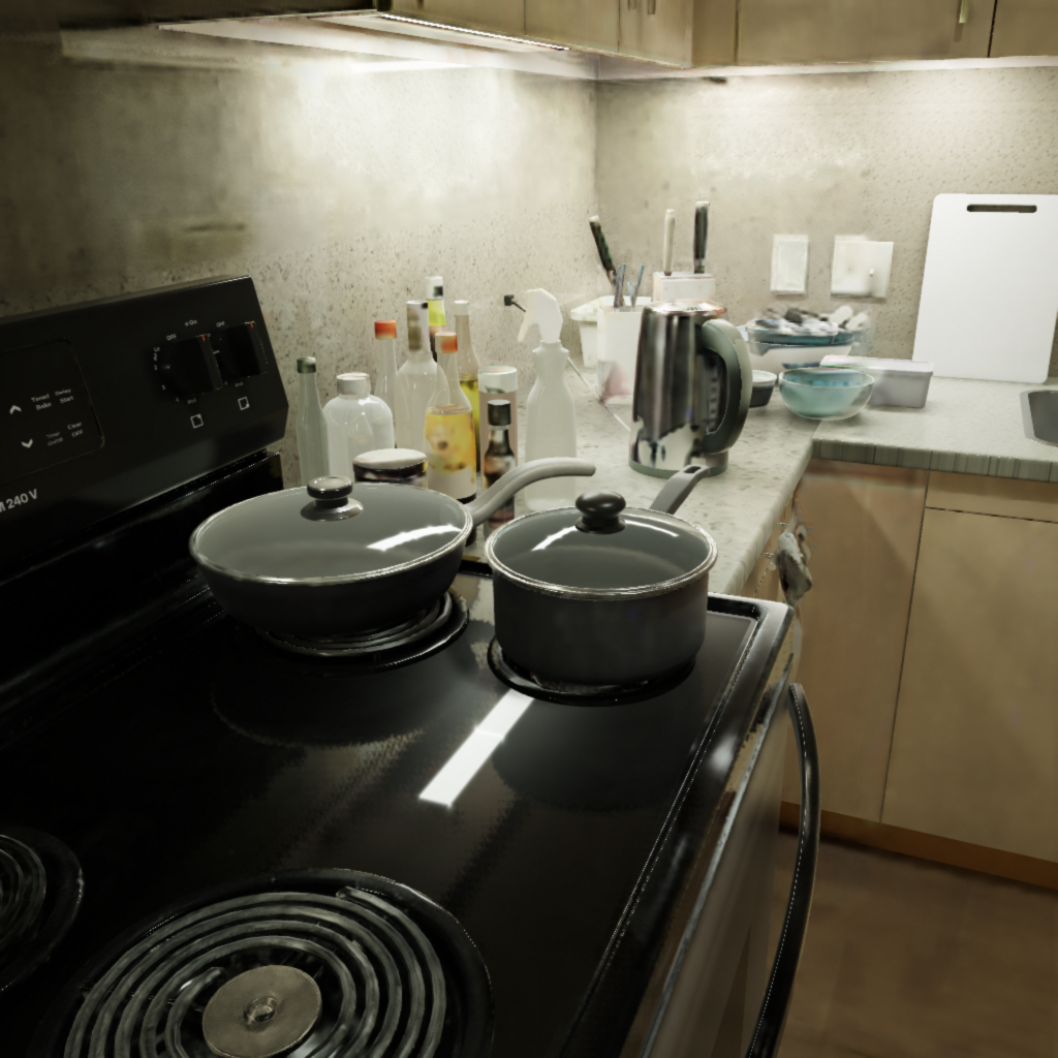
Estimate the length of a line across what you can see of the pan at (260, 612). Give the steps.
Real size ≈ 20.9 cm
Edge pixels: (219, 603), (452, 583)
Apparent size = sqrt((452 - 219)^2 + (603 - 583)^2) = 234 px
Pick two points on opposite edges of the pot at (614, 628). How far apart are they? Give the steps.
Real size ≈ 17.5 cm
Edge pixels: (495, 625), (705, 629)
Apparent size = sqrt((705 - 495)^2 + (629 - 625)^2) = 210 px
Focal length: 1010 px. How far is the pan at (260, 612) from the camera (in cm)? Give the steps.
Depth = focal length * real size / apparent size = 1010 * 20.9 / 234 = 90.2 cm
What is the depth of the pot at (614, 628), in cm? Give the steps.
Depth = focal length * real size / apparent size = 1010 * 17.5 / 210 = 84.2 cm
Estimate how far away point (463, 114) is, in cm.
168.3
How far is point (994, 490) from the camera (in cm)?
163.8
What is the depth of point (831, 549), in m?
1.78
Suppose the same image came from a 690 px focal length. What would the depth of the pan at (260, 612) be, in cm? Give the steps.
Depth = focal length * real size / apparent size = 690 * 20.9 / 234 = 61.6 cm
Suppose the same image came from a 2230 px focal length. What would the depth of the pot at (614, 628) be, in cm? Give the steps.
Depth = focal length * real size / apparent size = 2230 * 17.5 / 210 = 185.8 cm
